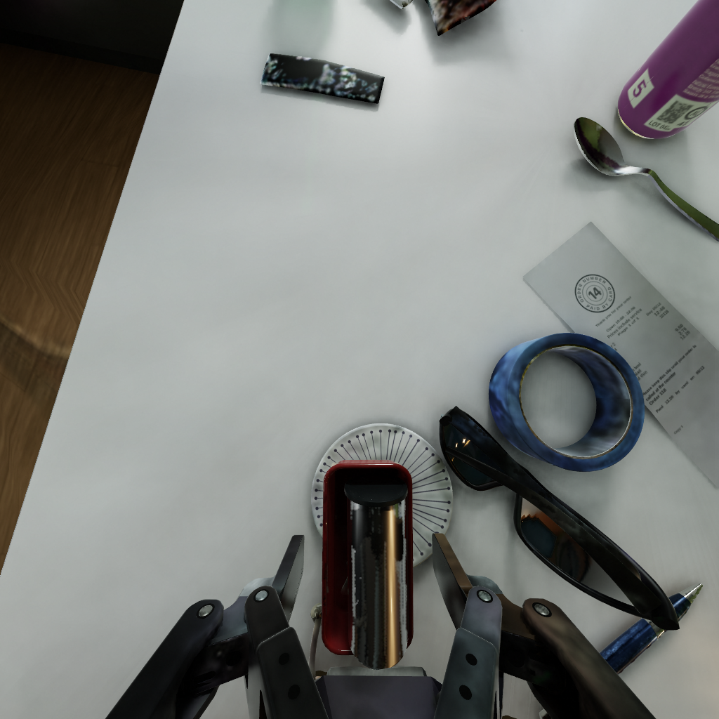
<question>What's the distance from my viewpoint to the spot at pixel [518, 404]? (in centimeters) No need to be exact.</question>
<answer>17 centimeters</answer>
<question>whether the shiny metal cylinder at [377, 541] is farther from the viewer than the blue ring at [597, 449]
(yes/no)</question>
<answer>no</answer>
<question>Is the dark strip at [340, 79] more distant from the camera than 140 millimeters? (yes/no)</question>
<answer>yes</answer>
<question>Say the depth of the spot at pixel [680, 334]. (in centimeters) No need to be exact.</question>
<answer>20 centimeters</answer>
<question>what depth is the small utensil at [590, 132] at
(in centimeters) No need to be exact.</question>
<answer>21 centimeters</answer>
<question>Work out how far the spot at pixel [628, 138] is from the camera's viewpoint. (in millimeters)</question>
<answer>224 millimeters</answer>
